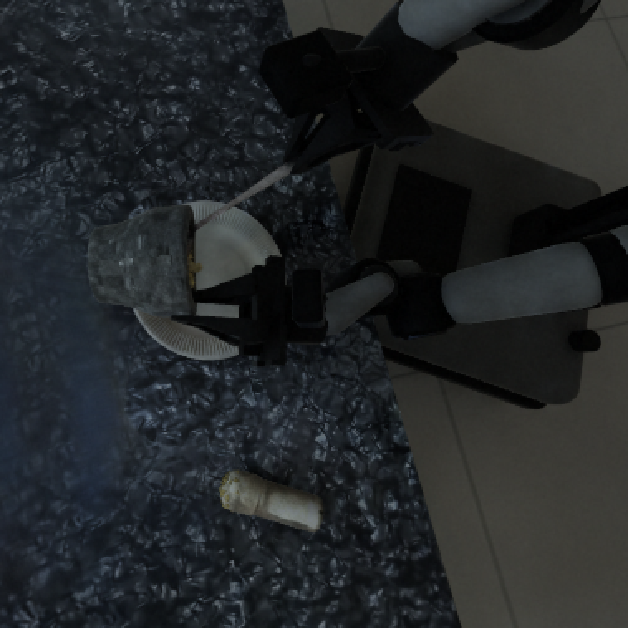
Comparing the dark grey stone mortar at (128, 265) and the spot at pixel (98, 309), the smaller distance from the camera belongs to the dark grey stone mortar at (128, 265).
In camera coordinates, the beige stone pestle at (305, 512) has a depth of 50.8 cm.
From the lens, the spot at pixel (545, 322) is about 99.4 cm away.
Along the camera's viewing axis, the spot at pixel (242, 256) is 55.4 cm out.
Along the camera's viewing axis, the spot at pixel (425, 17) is 28.8 cm out.
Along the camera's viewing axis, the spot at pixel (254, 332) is 42.4 cm out.
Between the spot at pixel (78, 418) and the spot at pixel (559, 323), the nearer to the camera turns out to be the spot at pixel (78, 418).
